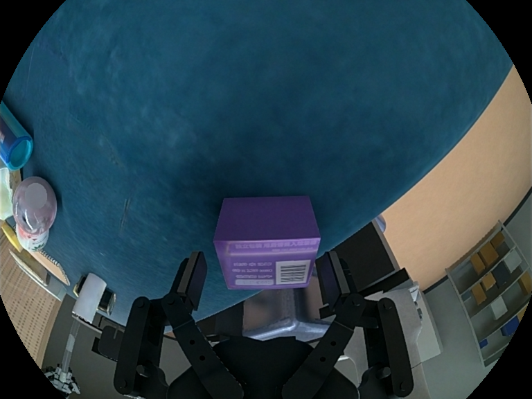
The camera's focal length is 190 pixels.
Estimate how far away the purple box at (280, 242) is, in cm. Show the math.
Real size ≈ 6.6 cm
Edge pixels: (214, 244), (319, 241)
Size in pixels = √((319 - 214)² + (244 - 241)²) = 105 px
Depth = focal length · real size / size in pixels = 190 · 6.6 / 105 = 11.9 cm
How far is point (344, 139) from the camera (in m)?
0.120
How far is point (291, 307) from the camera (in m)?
0.370
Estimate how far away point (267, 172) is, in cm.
13.6
